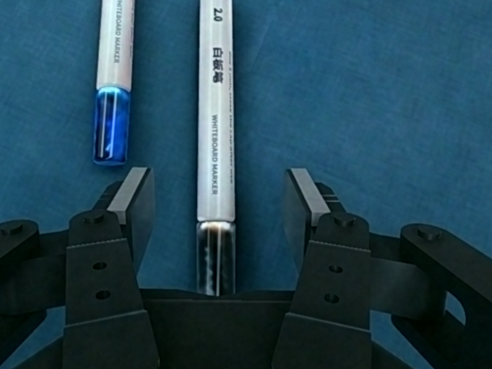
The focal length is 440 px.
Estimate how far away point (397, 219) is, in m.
0.192
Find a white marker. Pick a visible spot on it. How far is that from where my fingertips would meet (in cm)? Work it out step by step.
Where the fingertips would meet: pixel (218, 199), depth ≈ 15.2 cm
White marker: pixel (212, 78), depth ≈ 19.4 cm
Forward = object depth - fingertip depth = 19.4 - 15.2 = 4.2 cm
Right of the fingertips ≈ -0.2 cm
Down from the fingertips ≈ -4.6 cm
Straight-line distance = √(forward² + right² + down²) = √(4.2² + (-0.2)² + (-4.6)²) = 6.2 cm
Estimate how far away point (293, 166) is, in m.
0.199
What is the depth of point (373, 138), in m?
0.202
